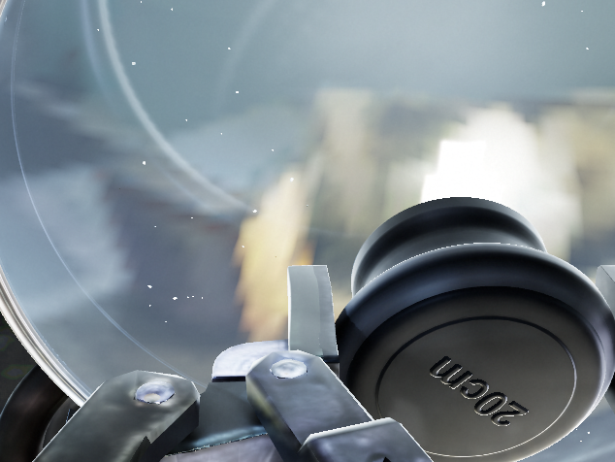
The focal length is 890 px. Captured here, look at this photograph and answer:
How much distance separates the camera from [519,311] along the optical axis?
14.2 centimetres

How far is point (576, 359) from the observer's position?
14.8 centimetres

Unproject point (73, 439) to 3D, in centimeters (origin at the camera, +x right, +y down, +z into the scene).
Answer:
(-2.8, 2.5, 10.7)

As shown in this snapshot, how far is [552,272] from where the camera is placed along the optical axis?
14.3 cm

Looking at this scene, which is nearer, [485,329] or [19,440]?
[485,329]

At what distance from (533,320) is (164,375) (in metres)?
0.060

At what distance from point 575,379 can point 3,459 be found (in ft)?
1.120

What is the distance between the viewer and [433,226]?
0.162 meters

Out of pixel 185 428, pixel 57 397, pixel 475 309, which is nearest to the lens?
pixel 185 428

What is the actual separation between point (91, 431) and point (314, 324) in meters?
0.044

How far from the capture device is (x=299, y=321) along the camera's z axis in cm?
14.3

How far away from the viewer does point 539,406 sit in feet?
0.506

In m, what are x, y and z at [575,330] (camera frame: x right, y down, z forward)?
(0.044, 0.016, 0.145)

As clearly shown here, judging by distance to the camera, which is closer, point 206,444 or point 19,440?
point 206,444

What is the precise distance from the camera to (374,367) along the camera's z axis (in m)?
0.149

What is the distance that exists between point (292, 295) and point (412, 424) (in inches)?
1.25

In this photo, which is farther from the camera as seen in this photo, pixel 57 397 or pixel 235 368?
pixel 57 397

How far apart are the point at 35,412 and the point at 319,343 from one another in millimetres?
303

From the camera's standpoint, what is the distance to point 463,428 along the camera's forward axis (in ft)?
0.516

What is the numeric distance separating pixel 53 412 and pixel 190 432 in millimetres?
312

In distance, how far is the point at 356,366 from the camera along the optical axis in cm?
14.9

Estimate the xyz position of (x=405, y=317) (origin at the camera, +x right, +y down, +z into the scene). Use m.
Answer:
(0.016, 0.014, 0.143)

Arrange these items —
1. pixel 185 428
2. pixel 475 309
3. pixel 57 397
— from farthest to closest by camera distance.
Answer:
pixel 57 397
pixel 475 309
pixel 185 428
